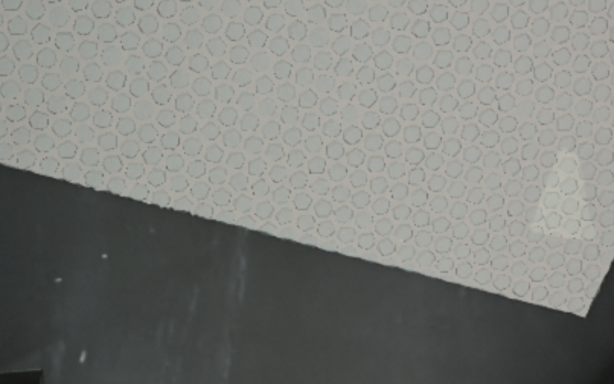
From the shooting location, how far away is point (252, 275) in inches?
28.73

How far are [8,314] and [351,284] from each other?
0.180 meters

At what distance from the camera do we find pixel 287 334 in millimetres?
748

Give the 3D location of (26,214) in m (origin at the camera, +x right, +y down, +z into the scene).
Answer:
(-0.139, 0.011, 0.689)

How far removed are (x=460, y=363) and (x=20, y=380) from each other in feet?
2.114

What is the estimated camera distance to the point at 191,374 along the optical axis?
2.445ft

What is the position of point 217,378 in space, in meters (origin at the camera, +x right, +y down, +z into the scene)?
(-0.048, 0.100, 0.750)

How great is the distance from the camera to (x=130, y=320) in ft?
2.378

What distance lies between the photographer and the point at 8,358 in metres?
0.718

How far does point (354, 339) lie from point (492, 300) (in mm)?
78

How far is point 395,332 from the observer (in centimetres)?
76.2

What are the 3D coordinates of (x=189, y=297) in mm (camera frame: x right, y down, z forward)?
(-61, 55, 727)

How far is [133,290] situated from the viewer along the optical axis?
0.718 metres

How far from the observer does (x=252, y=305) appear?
0.737 m

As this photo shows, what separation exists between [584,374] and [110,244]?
28.2 cm

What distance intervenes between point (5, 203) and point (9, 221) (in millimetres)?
10

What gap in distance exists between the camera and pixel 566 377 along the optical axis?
79.8cm

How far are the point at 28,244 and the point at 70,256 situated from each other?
0.023m
